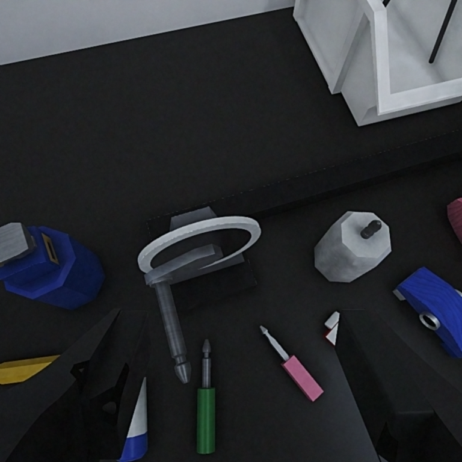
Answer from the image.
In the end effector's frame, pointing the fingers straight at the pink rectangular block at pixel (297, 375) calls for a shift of 49 millimetres right and 128 millimetres down.
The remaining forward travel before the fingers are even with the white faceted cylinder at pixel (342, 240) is 130 millimetres.
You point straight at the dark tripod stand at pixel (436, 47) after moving 233 millimetres right and 138 millimetres up.
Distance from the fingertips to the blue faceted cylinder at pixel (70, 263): 179 millimetres.
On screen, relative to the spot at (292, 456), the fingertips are higher.
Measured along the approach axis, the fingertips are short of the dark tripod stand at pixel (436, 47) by 330 millimetres.
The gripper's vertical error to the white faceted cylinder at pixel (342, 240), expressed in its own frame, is 19 millimetres down.
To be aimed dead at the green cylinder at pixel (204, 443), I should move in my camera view down.
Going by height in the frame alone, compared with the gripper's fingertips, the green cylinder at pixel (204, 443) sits lower.
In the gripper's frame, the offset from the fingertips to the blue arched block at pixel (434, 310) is 164 millimetres right, 81 millimetres down and 128 millimetres forward.
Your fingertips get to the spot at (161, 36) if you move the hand 95 millimetres left, 157 millimetres up and 383 millimetres forward.
